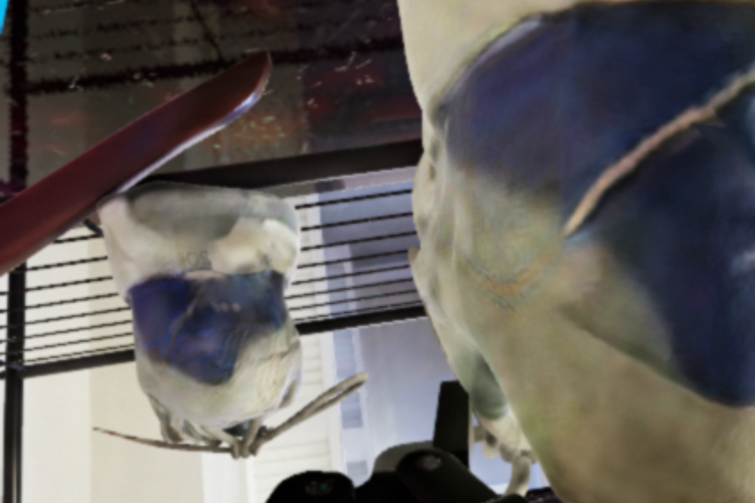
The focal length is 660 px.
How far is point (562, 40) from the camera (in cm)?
8.9
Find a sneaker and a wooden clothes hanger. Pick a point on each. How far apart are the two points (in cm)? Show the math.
Sneaker: at (199, 258), depth ≈ 27.4 cm
Wooden clothes hanger: at (101, 174), depth ≈ 28.7 cm
Gap in the image plane ≈ 6.1 cm
Depth gap = 28.7 - 27.4 = 1.3 cm
Straight-line distance = √(gap in the image plane² + depth gap²) = √(6.1² + 1.3²) = 6.2 cm
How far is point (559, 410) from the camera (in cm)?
8.8
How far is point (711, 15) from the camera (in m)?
0.08
